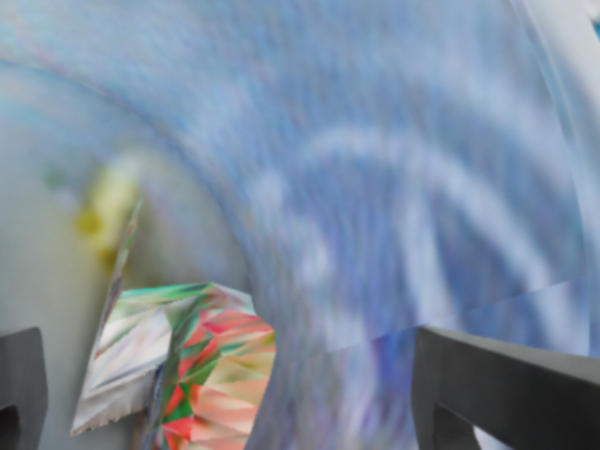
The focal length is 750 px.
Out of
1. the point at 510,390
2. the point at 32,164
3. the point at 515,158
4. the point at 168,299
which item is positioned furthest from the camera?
the point at 32,164

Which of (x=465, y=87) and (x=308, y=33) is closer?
(x=465, y=87)

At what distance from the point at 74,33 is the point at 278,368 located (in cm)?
14.9

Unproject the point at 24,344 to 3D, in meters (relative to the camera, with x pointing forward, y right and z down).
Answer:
(0.107, -0.040, 0.017)

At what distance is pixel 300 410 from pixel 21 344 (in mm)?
158

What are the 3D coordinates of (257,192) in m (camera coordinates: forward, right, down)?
(0.287, -0.016, -0.012)

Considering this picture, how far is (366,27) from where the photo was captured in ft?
0.742

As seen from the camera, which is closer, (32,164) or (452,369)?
(452,369)

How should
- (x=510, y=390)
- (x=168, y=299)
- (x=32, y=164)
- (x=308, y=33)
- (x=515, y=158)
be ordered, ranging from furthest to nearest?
(x=32, y=164) > (x=168, y=299) > (x=308, y=33) > (x=515, y=158) > (x=510, y=390)

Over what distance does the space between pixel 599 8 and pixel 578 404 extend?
0.366 meters

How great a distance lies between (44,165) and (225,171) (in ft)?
0.233

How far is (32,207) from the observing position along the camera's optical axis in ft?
0.929

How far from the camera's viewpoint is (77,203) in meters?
0.289

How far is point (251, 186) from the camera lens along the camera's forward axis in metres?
0.289

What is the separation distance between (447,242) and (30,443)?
132 millimetres

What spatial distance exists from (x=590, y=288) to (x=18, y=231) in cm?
20.2

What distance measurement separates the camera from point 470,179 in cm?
20.5

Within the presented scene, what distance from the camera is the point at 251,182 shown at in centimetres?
28.8

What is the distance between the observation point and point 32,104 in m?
0.298

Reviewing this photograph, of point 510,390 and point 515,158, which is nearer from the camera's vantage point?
point 510,390

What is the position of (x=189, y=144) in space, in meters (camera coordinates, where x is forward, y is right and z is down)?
(0.305, -0.045, -0.032)

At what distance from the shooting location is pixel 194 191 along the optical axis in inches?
12.09

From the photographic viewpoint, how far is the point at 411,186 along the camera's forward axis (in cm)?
22.4
